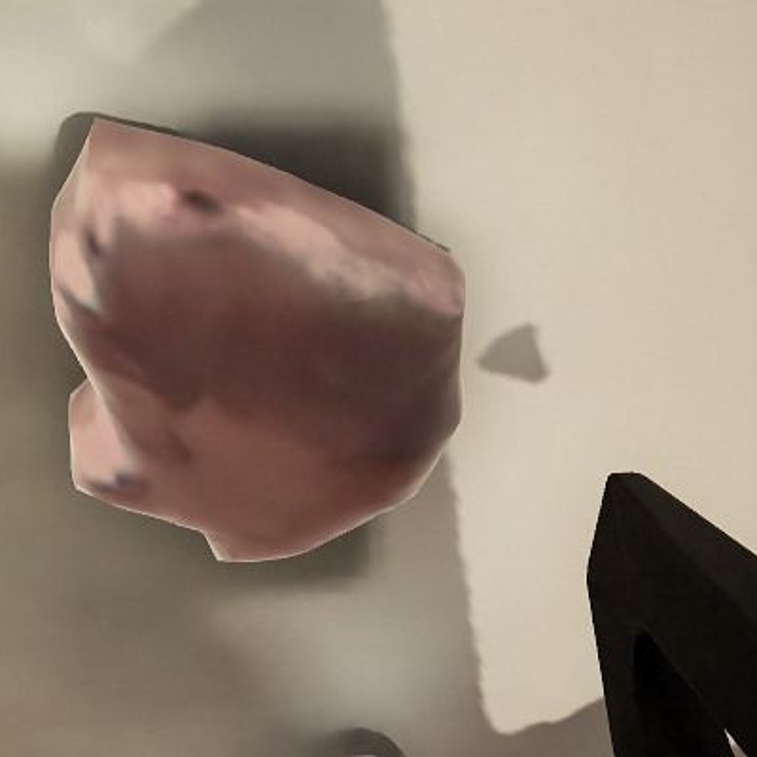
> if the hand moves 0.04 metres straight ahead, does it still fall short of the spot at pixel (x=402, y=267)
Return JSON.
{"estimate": false}
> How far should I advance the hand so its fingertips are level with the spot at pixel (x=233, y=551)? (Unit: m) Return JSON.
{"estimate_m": 0.02}
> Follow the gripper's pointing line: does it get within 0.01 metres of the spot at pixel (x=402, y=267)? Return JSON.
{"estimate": false}
